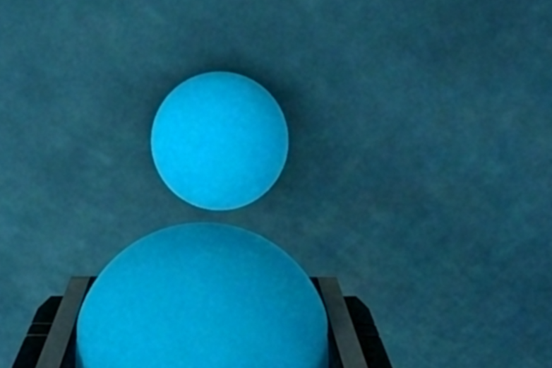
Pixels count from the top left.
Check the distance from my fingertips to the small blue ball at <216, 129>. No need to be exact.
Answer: 6 centimetres.
